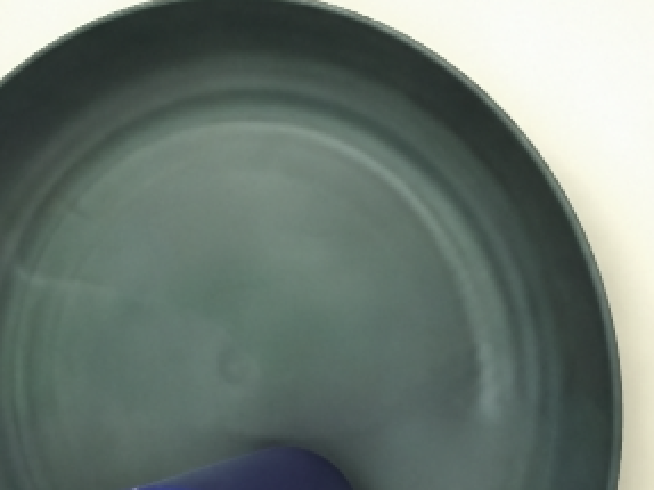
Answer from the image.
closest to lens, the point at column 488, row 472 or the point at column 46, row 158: the point at column 488, row 472
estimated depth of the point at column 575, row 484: 0.15 metres
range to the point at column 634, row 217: 0.18 metres
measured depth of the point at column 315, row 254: 0.20 metres
